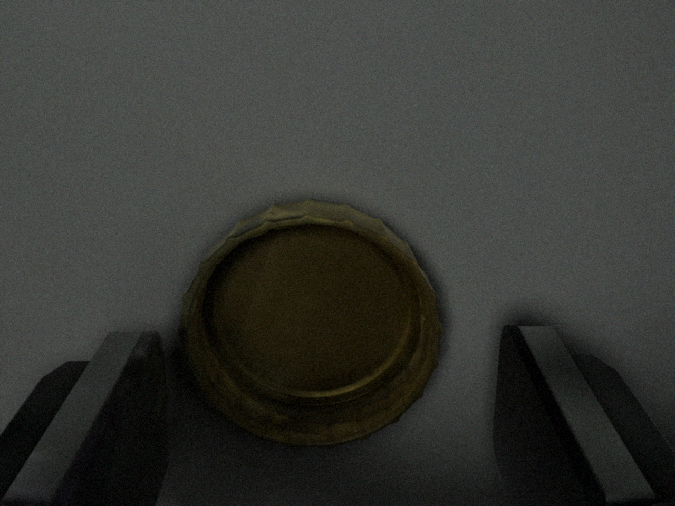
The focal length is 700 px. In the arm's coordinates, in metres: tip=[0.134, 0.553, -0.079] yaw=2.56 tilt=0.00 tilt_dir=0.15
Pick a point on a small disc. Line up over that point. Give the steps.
Small disc: at (335, 296)
Spot straight below the gripper: (335, 326)
Gap right in the picture ≈ 0.000 m
Gap up in the picture ≈ 0.006 m
Picture right, in the arm's axes = (cos(yaw), sin(yaw)) = (cos(2.56), sin(2.56)) = (-0.836, 0.549)
Picture up, in the arm's axes = (-sin(yaw), cos(yaw)) = (-0.549, -0.836)
Move = gap right × picture right + gap up × picture up = 0.000 × (-0.836, 0.549) + 0.006 × (-0.549, -0.836) = (-0.003, -0.005) m
New position = tip + move = (0.134, 0.553) + (-0.003, -0.005) = (0.131, 0.548) m
Length of the move = √((-0.003)² + (-0.005)²) = 0.006 m
Lined up already (within 0.02 m)? 0.006 < 0.02, so yes
